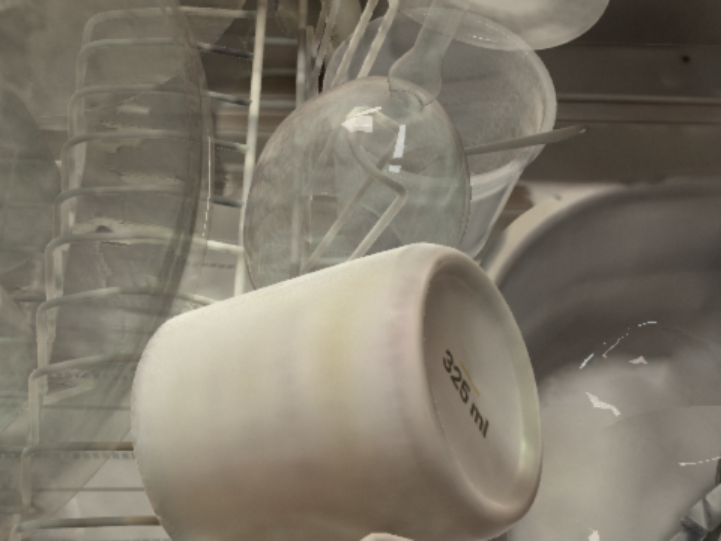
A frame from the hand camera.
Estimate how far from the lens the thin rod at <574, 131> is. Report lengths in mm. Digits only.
380

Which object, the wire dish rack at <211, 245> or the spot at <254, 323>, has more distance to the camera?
wire dish rack at <211, 245>

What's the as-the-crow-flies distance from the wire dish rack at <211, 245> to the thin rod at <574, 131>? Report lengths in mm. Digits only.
142

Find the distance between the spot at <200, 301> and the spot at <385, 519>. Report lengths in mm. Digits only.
114

